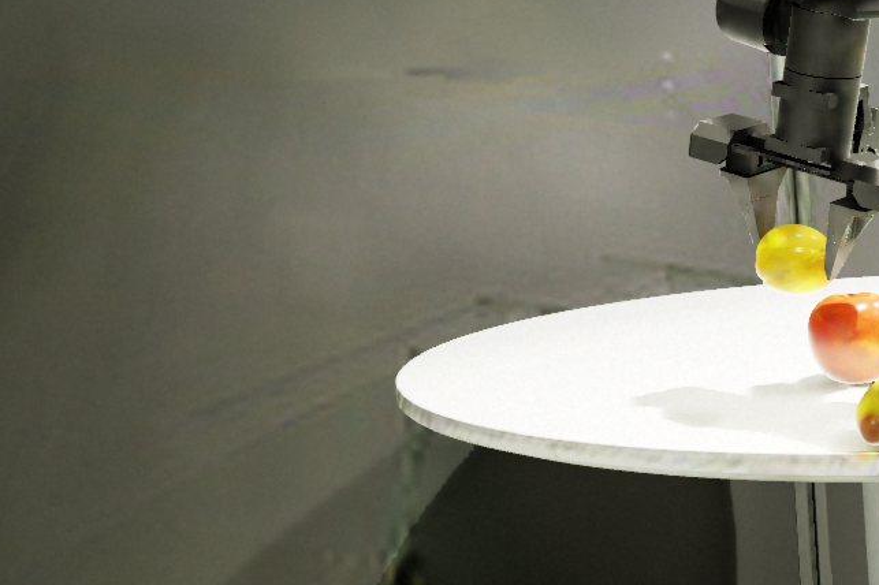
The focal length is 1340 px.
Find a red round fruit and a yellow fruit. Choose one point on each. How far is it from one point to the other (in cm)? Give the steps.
Red round fruit: at (853, 347), depth ~ 108.9 cm
Yellow fruit: at (781, 265), depth ~ 101.5 cm
Difference across the image ~ 9.8 cm
Depth difference = 108.9 - 101.5 = 7.4 cm
Straight-line distance = sqrt(difference across the image**2 + depth difference**2) = sqrt(9.8**2 + 7.4**2) = 12.3 cm
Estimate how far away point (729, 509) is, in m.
1.960
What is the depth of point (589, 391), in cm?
117.5
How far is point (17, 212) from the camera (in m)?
1.500
